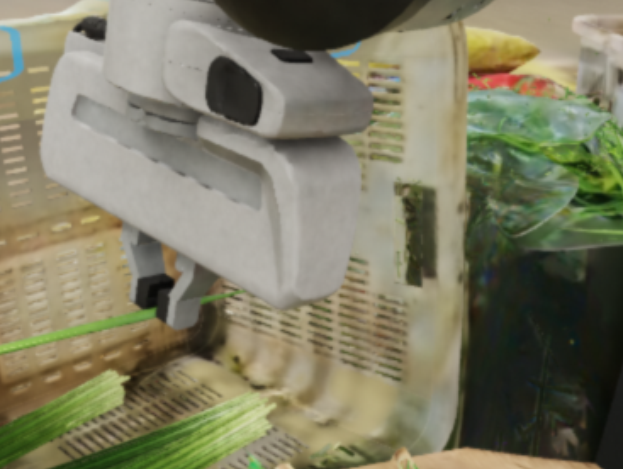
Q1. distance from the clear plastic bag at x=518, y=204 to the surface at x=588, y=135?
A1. about 135 mm

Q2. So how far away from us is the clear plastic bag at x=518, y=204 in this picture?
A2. about 808 mm

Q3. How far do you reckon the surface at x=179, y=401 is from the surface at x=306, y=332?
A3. about 163 mm

